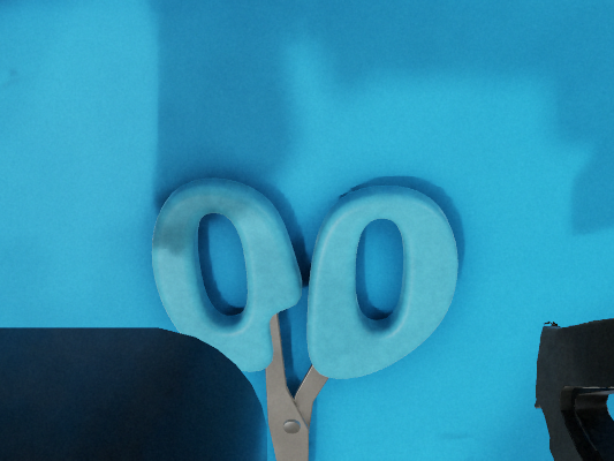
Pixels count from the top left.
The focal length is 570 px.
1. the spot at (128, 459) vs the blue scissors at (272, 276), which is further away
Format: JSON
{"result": "blue scissors at (272, 276)"}
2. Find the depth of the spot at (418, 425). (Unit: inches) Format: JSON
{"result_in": 6.7}
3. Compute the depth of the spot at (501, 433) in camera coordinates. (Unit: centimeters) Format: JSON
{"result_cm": 17.1}
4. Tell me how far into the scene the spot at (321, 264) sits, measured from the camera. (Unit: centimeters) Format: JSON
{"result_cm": 13.6}
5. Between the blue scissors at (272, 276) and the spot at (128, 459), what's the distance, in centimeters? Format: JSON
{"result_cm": 12.0}
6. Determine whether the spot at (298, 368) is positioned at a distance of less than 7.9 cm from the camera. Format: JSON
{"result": false}
